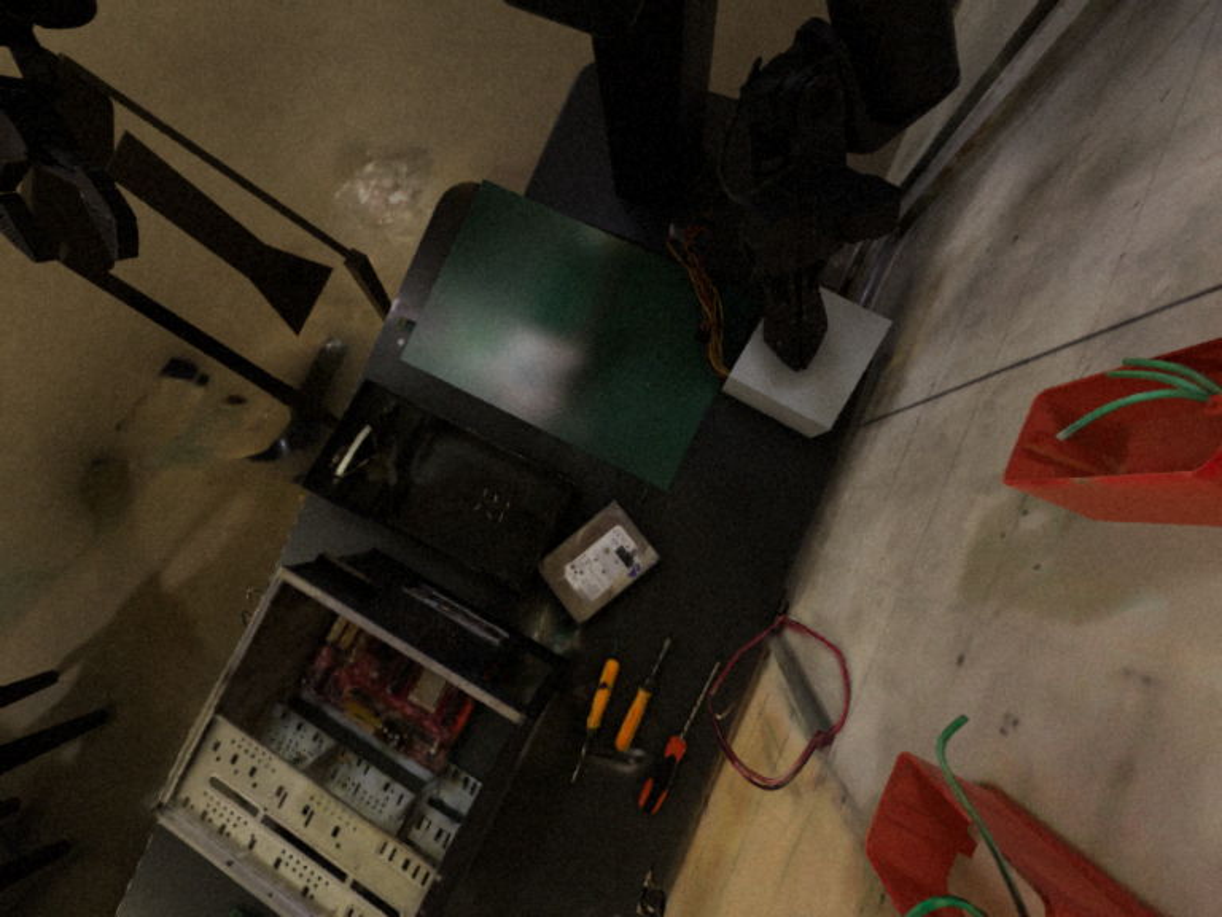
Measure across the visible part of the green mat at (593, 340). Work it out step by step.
Actual size ~ 44.6 cm
Opposite edges: (442, 268), (712, 397)
Apparent size = sqrt((712 - 442)**2 + (397 - 268)**2) = 299 px
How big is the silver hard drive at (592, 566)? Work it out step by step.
Actual size ~ 13.9 cm
Opposite edges: (557, 595), (638, 529)
Apparent size = sqrt((638 - 557)**2 + (595 - 529)**2) = 104 px
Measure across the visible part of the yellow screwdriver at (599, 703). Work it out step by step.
Actual size ~ 16.8 cm
Opposite edges: (573, 782), (614, 660)
Apparent size = sqrt((614 - 573)**2 + (782 - 660)**2) = 129 px
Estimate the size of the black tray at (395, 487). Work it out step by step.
Actual size ~ 33.7 cm
Opposite edges: (332, 431), (548, 539)
Apparent size = sqrt((548 - 332)**2 + (539 - 431)**2) = 241 px
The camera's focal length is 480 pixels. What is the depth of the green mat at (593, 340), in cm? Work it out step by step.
Depth = focal length * actual size / apparent size = 480 * 44.6 / 299 = 71.6 cm
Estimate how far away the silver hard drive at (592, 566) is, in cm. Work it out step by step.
Depth = focal length * actual size / apparent size = 480 * 13.9 / 104 = 64.2 cm
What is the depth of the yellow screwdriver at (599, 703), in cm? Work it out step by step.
Depth = focal length * actual size / apparent size = 480 * 16.8 / 129 = 62.5 cm
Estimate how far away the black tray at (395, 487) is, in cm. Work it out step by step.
Depth = focal length * actual size / apparent size = 480 * 33.7 / 241 = 67.1 cm
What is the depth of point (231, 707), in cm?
57.6
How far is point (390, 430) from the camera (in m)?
0.670
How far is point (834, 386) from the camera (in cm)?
57.0
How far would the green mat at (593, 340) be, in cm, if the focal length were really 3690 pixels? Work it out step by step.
Depth = focal length * actual size / apparent size = 3690 * 44.6 / 299 = 550.4 cm
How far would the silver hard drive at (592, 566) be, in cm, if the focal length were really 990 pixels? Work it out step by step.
Depth = focal length * actual size / apparent size = 990 * 13.9 / 104 = 132.3 cm
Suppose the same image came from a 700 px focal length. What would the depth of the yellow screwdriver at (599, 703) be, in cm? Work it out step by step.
Depth = focal length * actual size / apparent size = 700 * 16.8 / 129 = 91.2 cm
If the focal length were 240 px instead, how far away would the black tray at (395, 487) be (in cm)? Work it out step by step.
Depth = focal length * actual size / apparent size = 240 * 33.7 / 241 = 33.6 cm
